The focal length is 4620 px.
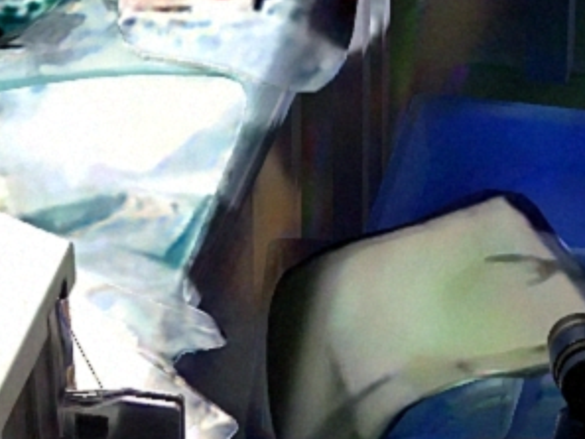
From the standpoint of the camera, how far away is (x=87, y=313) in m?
4.818

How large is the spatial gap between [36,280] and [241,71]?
0.913 m

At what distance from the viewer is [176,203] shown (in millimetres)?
4995

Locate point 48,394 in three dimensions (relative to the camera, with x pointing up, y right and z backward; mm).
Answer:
(-167, -233, -4410)

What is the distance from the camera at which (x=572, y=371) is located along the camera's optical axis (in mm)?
4486

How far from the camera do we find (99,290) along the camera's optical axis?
15.880ft

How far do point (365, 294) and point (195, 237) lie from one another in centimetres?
42.1

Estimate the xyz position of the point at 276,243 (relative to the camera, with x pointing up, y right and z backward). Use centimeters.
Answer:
(-2.9, -1.9, -558.2)

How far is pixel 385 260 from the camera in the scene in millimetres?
5353

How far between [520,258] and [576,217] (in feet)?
1.851

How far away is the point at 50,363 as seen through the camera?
14.400 feet

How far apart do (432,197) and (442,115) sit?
0.393 ft

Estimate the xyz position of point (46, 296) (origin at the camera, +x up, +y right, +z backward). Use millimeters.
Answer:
(-72, -232, -4343)

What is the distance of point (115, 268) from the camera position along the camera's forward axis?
16.053 feet

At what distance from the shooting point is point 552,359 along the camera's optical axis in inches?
178.40

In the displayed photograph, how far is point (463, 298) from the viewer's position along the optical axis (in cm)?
527.8

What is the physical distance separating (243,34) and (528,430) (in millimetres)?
578

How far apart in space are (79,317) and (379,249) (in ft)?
2.159
